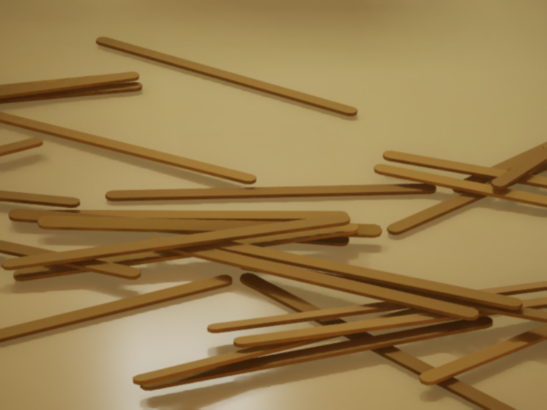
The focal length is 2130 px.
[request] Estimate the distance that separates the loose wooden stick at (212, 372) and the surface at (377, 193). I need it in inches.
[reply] 4.7in
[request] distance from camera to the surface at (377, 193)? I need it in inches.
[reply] 27.3in
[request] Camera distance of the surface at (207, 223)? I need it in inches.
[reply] 26.3in
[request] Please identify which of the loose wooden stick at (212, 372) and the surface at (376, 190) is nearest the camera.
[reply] the loose wooden stick at (212, 372)
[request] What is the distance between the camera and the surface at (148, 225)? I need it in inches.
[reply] 26.3in
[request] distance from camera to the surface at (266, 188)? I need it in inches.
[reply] 27.3in
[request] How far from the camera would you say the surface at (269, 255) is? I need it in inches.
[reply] 25.5in
